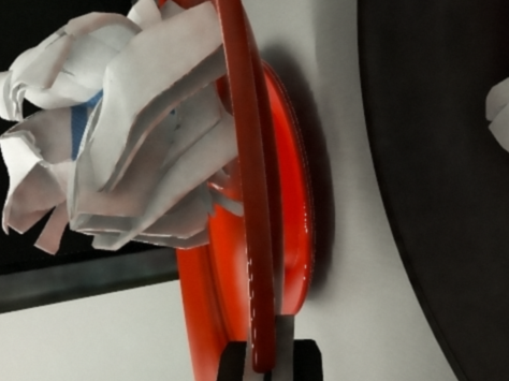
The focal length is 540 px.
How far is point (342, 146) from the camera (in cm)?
41.4
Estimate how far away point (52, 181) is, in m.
0.293
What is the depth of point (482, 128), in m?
0.241
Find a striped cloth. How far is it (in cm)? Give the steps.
Location: (154, 148)
Opposite edges: (101, 13), (125, 243)
Apparent span = sqrt((125 - 101)^2 + (243 - 13)^2) = 231 px
Real span: about 8.3 cm
Depth = focal length * real span / apparent span = 540 * 8.3 / 231 = 19.4 cm
